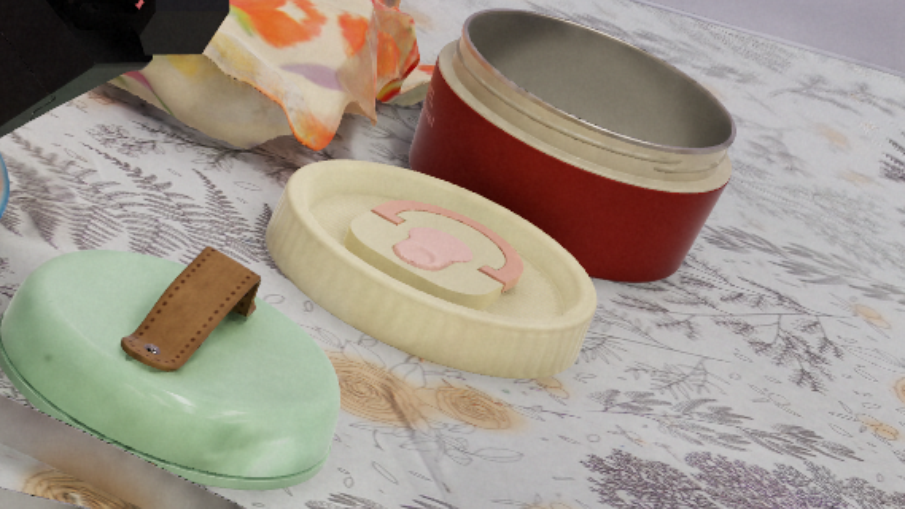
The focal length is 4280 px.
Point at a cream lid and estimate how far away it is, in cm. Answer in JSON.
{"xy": [382, 247], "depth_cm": 147.5}
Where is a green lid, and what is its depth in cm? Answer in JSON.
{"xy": [237, 417], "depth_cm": 129.8}
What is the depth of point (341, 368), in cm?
141.7
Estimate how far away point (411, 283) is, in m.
1.466
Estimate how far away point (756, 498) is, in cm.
144.3
